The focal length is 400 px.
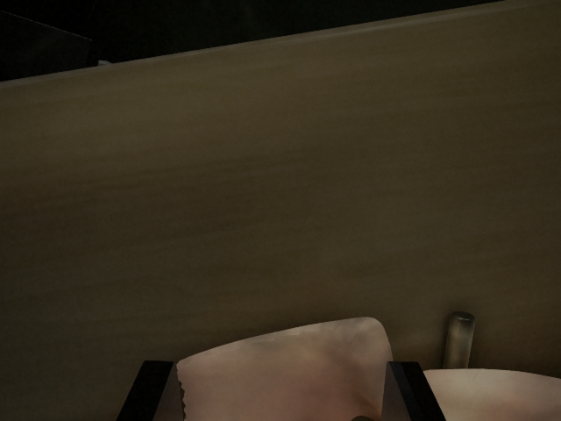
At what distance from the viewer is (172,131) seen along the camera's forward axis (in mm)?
139

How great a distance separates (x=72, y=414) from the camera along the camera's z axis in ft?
0.51

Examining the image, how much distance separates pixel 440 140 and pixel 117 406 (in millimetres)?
160

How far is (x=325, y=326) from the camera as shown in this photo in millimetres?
125

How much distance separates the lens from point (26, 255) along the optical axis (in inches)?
5.68

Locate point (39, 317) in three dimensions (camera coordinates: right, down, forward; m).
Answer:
(-0.090, 0.040, 0.149)

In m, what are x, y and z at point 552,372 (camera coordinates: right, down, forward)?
(0.113, 0.067, 0.165)

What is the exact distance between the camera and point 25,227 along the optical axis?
0.14m

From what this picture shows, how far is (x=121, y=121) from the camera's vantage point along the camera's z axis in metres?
0.14

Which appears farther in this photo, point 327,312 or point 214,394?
point 327,312

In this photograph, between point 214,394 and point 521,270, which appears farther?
point 521,270

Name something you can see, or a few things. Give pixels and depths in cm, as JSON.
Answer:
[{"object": "shiny grey cylinder", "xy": [452, 355], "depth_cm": 15.4}]

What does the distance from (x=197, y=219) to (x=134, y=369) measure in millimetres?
65

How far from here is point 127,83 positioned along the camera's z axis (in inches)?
5.34

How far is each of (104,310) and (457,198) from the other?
0.455 feet

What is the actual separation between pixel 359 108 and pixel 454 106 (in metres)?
0.03

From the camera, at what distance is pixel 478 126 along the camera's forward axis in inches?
5.72

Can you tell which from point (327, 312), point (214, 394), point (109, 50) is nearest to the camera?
point (214, 394)
